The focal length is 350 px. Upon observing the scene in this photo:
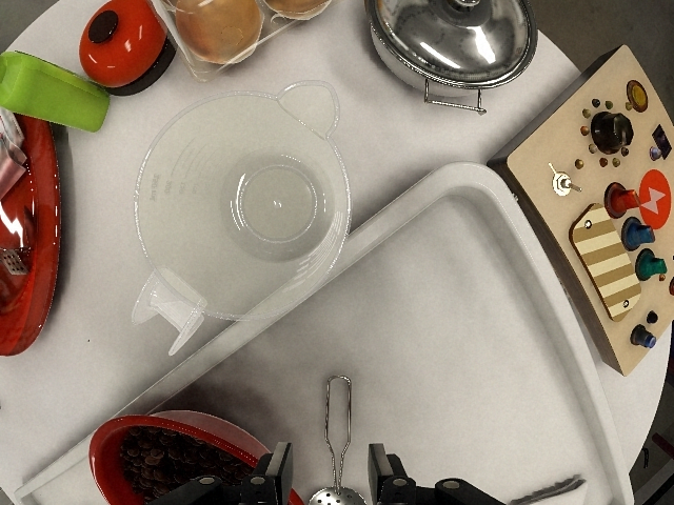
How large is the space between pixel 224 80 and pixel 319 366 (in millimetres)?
189

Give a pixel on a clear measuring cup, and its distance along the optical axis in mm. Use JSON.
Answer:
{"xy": [240, 161], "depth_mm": 189}

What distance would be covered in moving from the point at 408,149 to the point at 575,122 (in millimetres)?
106

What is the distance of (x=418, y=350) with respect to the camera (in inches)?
8.14

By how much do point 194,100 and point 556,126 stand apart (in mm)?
218

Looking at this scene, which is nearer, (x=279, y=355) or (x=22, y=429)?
(x=279, y=355)

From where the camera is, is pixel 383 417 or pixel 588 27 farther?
pixel 588 27

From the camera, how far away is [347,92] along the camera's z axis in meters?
0.19

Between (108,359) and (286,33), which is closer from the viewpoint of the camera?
(286,33)

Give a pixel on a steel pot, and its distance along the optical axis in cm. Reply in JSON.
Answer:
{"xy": [445, 88], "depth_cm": 16.9}

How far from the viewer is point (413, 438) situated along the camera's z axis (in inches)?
8.55

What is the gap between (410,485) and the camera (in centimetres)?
10.3

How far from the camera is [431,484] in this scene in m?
0.23

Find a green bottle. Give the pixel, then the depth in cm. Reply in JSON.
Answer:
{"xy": [57, 89], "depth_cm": 13.7}

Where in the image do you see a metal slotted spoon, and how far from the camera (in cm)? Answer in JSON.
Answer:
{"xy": [334, 493], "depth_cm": 22.4}

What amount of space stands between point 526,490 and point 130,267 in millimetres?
374

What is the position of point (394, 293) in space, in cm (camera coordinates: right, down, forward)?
(3.4, 2.4, 20.2)

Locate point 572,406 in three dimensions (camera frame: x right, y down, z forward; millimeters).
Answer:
(189, 124, 214)

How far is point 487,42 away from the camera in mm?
142

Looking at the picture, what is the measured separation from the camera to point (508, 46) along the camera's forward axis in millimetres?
143

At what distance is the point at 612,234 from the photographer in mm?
165
